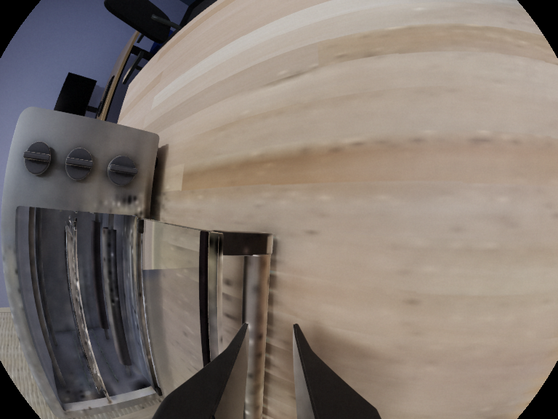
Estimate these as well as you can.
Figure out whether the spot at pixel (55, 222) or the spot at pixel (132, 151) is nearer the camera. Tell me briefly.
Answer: That's the spot at pixel (132, 151).
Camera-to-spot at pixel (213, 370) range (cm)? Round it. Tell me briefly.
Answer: It's 7 centimetres away.
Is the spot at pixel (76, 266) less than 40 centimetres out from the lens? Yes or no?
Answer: Yes
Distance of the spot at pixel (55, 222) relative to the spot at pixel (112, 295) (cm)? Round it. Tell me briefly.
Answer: I get 25 centimetres.
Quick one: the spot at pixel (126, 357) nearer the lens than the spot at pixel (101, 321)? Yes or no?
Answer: Yes
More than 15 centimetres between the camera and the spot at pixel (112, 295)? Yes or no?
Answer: Yes
